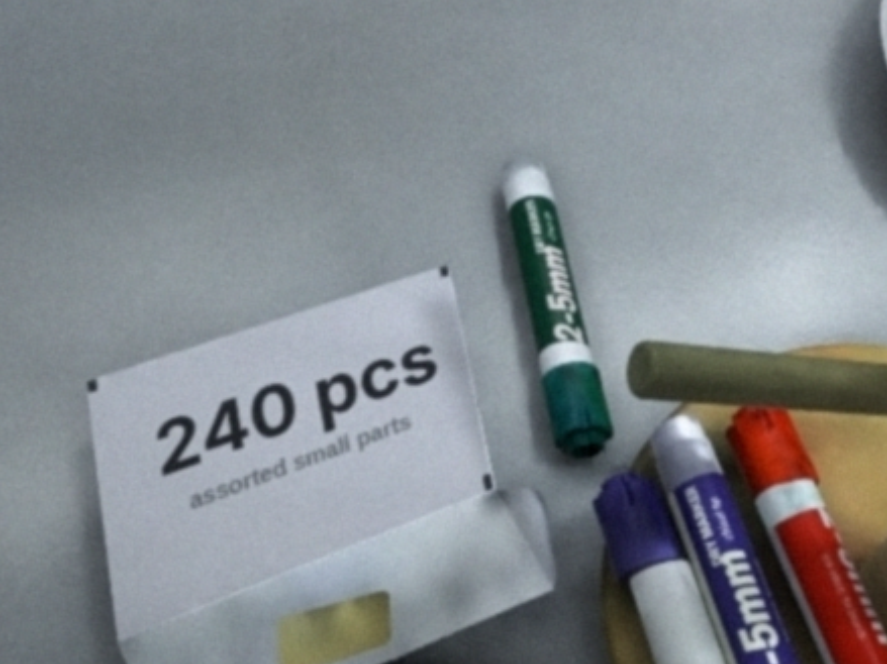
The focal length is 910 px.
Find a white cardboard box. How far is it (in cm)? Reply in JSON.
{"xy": [348, 447], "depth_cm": 26.1}
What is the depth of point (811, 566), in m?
0.250
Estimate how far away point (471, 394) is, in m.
0.268
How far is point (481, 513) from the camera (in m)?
0.253
